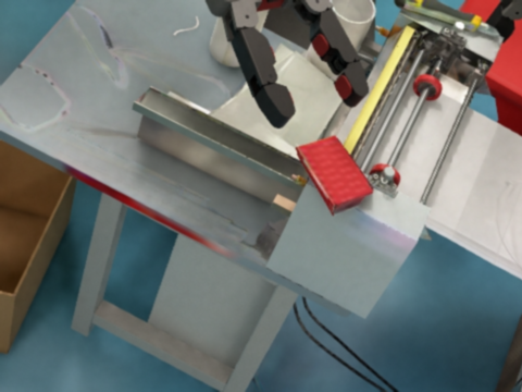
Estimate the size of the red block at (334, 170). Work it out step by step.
True span ~ 11.7 cm
Edges: (317, 140), (356, 206)
Apparent span = sqrt((356 - 317)**2 + (206 - 140)**2) = 77 px
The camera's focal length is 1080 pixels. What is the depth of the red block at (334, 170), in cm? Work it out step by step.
Distance = focal length * true span / apparent span = 1080 * 11.7 / 77 = 164.1 cm
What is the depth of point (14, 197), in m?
2.307
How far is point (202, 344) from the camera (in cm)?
216.3
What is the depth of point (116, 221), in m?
1.890
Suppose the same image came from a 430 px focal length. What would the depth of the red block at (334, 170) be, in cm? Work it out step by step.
Distance = focal length * true span / apparent span = 430 * 11.7 / 77 = 65.3 cm
